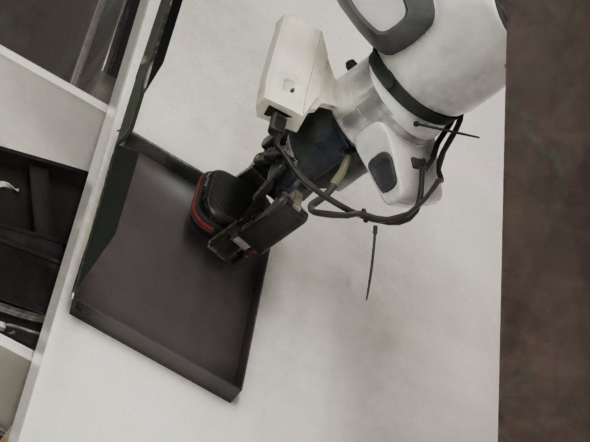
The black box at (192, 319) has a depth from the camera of 1.8 metres.
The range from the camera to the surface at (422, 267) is 2.1 metres.
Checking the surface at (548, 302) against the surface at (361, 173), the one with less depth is the surface at (548, 302).
